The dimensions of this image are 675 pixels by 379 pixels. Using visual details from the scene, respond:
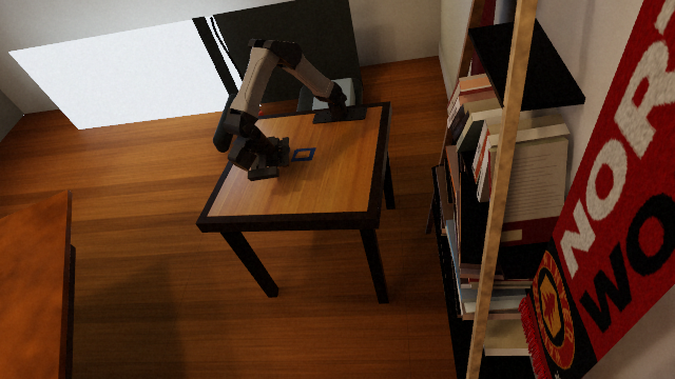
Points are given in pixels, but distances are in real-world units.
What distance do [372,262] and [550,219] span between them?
0.65 metres

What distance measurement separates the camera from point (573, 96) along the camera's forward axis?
2.044 ft

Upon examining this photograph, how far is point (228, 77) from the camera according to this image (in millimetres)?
2392

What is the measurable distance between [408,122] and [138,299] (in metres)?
1.61

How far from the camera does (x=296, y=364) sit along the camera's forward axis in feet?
4.75

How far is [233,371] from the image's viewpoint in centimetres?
147.8

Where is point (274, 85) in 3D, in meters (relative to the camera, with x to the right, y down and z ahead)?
(-0.389, -0.643, 2.423)

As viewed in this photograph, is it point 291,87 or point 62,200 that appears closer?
point 62,200

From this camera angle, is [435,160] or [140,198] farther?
[140,198]

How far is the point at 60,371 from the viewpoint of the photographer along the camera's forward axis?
949 mm

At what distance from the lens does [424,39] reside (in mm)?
2461

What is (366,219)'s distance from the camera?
3.468 feet

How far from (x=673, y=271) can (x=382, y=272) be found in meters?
1.04

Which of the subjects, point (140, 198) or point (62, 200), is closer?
point (62, 200)

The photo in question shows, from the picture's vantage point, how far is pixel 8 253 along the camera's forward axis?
1235mm

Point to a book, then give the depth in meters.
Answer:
(467, 97), 0.841 meters

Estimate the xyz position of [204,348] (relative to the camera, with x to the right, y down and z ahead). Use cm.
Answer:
(-53.1, 63.5, 155.7)

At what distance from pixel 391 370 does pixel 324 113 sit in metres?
0.96
